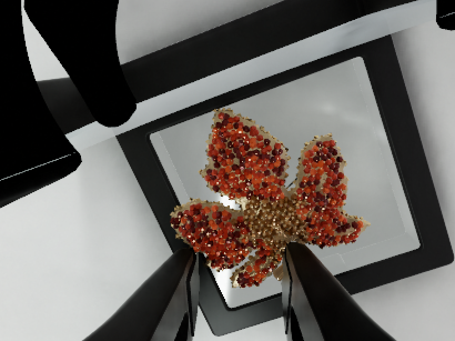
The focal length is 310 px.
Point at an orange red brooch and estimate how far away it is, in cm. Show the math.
Pixel: (252, 159)
Edge pixels: (176, 231), (339, 147)
Apparent span = sqrt((339 - 176)^2 + (231 - 147)^2) = 183 px
Real span ≈ 4.4 cm
Distance = focal length * real span / apparent span = 310 * 4.4 / 183 = 7.5 cm
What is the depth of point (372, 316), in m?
0.099
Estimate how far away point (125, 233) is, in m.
0.093
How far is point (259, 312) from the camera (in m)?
0.087
